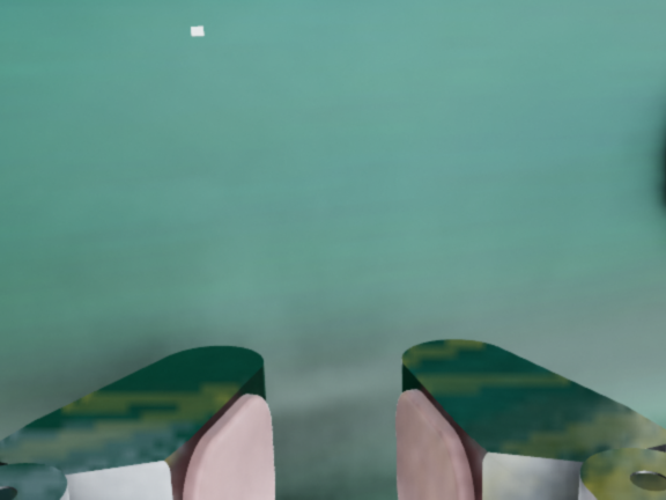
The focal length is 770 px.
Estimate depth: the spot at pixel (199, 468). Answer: 4.6 in
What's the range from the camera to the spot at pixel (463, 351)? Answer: 5.9 in
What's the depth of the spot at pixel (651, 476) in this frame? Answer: 3.9 in
